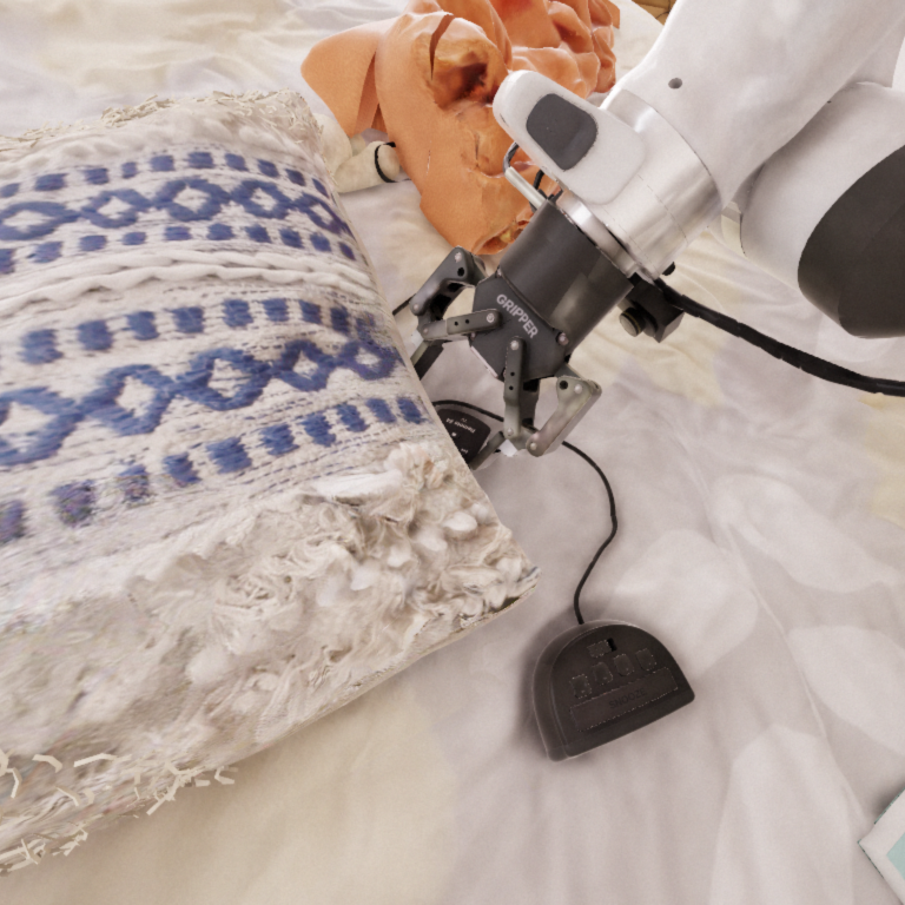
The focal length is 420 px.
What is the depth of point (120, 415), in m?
0.201
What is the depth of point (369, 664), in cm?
20.7
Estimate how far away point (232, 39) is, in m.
0.539
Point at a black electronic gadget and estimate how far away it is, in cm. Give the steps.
Pixel: (626, 675)
Edges: (535, 713), (666, 648)
Apparent span = √((666 - 535)² + (713 - 648)²) = 146 px
Actual span ≈ 9.4 cm
Depth = focal length · actual span / apparent span = 420 · 9.4 / 146 = 27.0 cm
